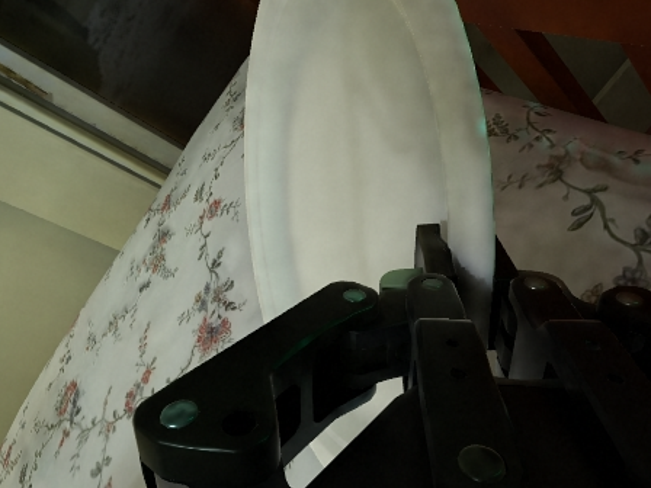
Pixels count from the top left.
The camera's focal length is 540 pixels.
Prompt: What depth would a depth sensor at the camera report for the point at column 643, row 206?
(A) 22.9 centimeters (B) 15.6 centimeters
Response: (A)

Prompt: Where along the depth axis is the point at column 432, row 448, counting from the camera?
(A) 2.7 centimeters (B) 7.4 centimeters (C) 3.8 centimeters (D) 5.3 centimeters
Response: (B)

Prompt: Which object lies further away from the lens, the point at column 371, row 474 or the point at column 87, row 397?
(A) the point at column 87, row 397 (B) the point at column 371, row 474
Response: (A)

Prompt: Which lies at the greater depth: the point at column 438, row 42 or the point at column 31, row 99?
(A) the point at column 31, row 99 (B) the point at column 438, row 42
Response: (A)

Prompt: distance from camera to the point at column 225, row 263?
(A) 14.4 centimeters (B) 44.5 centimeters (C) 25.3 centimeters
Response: (B)

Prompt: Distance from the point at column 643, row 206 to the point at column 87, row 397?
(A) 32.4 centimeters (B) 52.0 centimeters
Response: (B)

